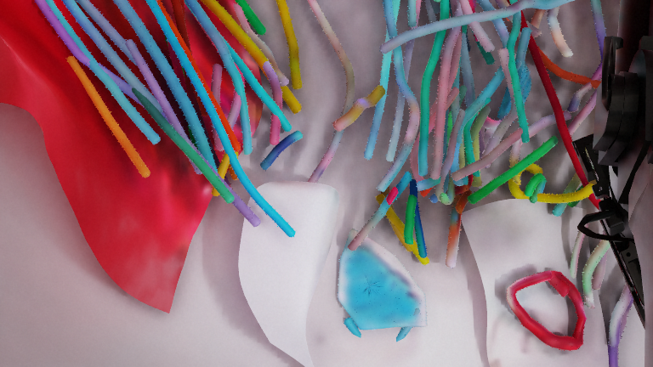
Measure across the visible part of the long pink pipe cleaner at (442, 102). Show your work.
Actual size ≈ 10.1 cm
Edge pixels: (432, 179), (452, 29)
Apparent size = √((452 - 432)² + (179 - 29)²) = 151 px
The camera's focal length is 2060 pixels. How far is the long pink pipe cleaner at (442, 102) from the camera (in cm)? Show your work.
Distance from the camera = focal length · actual size / apparent size = 2060 · 10.1 / 151 = 137.8 cm
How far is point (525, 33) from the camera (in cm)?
130.1
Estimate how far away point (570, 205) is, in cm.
133.8
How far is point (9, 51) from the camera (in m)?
1.25
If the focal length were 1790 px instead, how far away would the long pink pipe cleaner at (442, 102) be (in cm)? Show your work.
Distance from the camera = focal length · actual size / apparent size = 1790 · 10.1 / 151 = 119.7 cm
